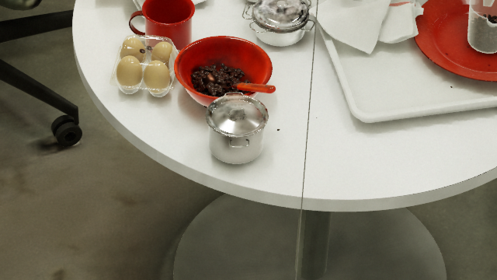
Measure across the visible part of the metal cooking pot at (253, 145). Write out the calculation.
Actual size ≈ 8.7 cm
Edges: (209, 141), (263, 147)
Size in pixels = √((263 - 209)² + (147 - 141)²) = 54 px
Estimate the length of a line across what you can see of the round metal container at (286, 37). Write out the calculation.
Actual size ≈ 9.2 cm
Edges: (261, 41), (312, 27)
Size in pixels = √((312 - 261)² + (41 - 27)²) = 53 px
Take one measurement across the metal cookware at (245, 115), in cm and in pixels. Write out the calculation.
Actual size ≈ 9.9 cm
Edges: (205, 115), (268, 115)
Size in pixels = 268 - 205 = 63 px
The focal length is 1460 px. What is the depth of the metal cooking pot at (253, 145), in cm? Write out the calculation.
Distance from the camera = focal length × actual size / size in pixels = 1460 × 8.7 / 54 = 235.2 cm
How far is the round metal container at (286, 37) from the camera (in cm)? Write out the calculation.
Distance from the camera = focal length × actual size / size in pixels = 1460 × 9.2 / 53 = 253.4 cm
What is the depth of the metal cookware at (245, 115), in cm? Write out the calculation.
Distance from the camera = focal length × actual size / size in pixels = 1460 × 9.9 / 63 = 229.4 cm
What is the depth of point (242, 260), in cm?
312.9
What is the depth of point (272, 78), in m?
2.49
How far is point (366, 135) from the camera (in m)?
2.40
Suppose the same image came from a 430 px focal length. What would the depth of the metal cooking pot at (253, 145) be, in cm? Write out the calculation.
Distance from the camera = focal length × actual size / size in pixels = 430 × 8.7 / 54 = 69.3 cm
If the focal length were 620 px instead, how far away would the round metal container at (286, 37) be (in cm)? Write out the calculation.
Distance from the camera = focal length × actual size / size in pixels = 620 × 9.2 / 53 = 107.6 cm
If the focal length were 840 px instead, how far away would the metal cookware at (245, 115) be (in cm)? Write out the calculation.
Distance from the camera = focal length × actual size / size in pixels = 840 × 9.9 / 63 = 132.0 cm
